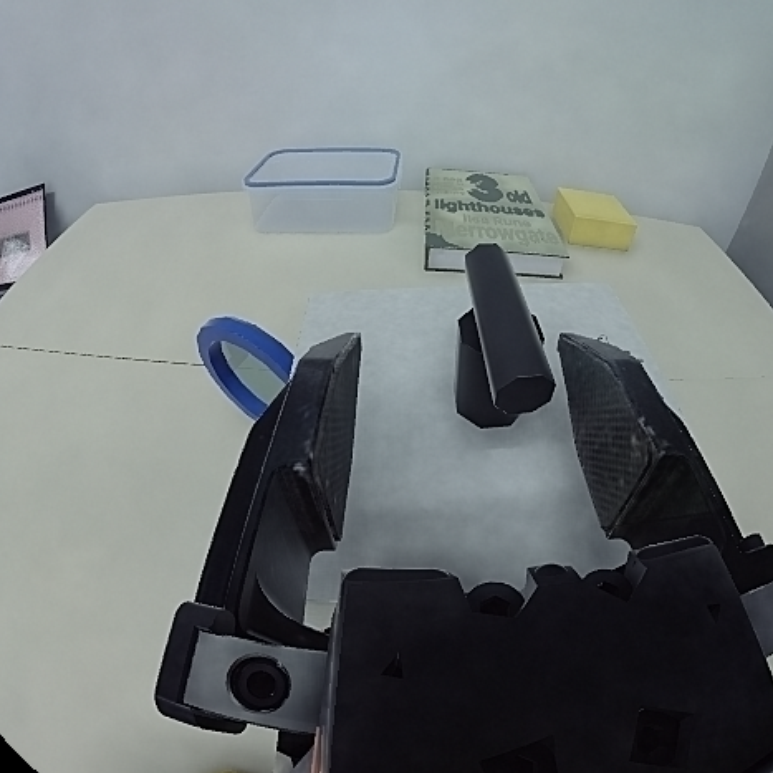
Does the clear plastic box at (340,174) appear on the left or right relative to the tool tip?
Hmm, left.
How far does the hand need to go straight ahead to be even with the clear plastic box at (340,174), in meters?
That'd be 0.430 m.
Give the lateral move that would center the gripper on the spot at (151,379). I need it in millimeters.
269 mm left, approximately.
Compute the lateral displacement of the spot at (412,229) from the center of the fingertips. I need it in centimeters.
About 2.9 cm left, I think.
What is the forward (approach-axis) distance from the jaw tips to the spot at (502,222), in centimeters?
About 40.0 cm.
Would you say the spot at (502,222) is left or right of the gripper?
Right, judging by the image.
